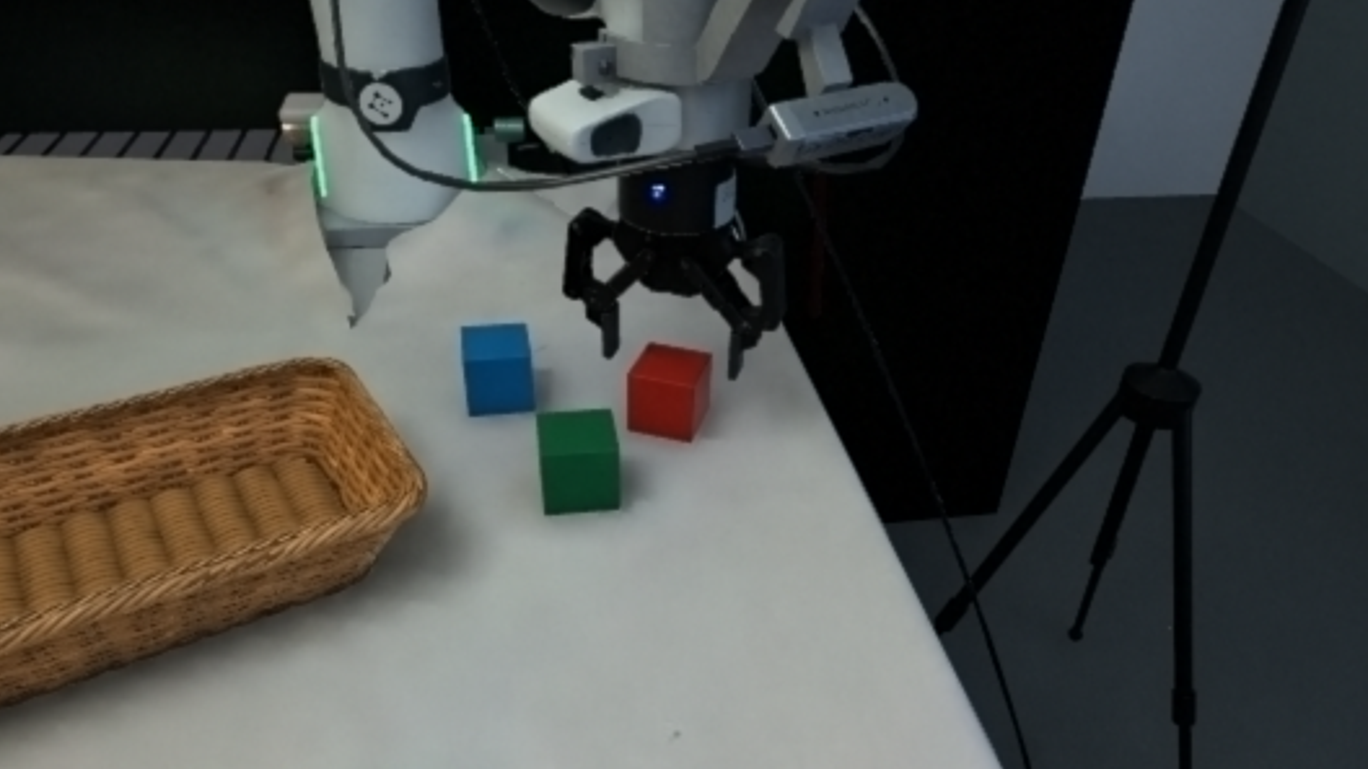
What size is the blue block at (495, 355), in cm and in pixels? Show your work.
Actual span: about 6.8 cm
Edges: (493, 323), (501, 414)
Span in the image = sqrt((501 - 493)^2 + (414 - 323)^2) = 91 px
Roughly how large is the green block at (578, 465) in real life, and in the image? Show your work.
Actual span: about 6.6 cm
Edges: (575, 411), (582, 512)
Span in the image = sqrt((582 - 575)^2 + (512 - 411)^2) = 101 px
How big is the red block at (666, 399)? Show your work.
Actual span: about 6.7 cm
Edges: (660, 437), (676, 347)
Span in the image = sqrt((676 - 660)^2 + (437 - 347)^2) = 91 px
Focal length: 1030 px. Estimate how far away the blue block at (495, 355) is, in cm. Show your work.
Distance from the camera = focal length * actual span / span in the image = 1030 * 6.8 / 91 = 77.0 cm
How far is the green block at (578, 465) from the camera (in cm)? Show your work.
Distance from the camera = focal length * actual span / span in the image = 1030 * 6.6 / 101 = 67.3 cm
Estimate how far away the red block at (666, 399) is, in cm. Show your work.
Distance from the camera = focal length * actual span / span in the image = 1030 * 6.7 / 91 = 75.8 cm
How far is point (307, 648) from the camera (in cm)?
56.7
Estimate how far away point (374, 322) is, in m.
0.87
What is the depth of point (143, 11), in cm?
116.7
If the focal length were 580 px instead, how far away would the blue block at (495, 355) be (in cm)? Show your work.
Distance from the camera = focal length * actual span / span in the image = 580 * 6.8 / 91 = 43.3 cm
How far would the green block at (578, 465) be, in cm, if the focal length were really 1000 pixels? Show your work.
Distance from the camera = focal length * actual span / span in the image = 1000 * 6.6 / 101 = 65.3 cm
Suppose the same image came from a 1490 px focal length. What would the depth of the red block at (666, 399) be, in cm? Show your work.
Distance from the camera = focal length * actual span / span in the image = 1490 * 6.7 / 91 = 109.7 cm
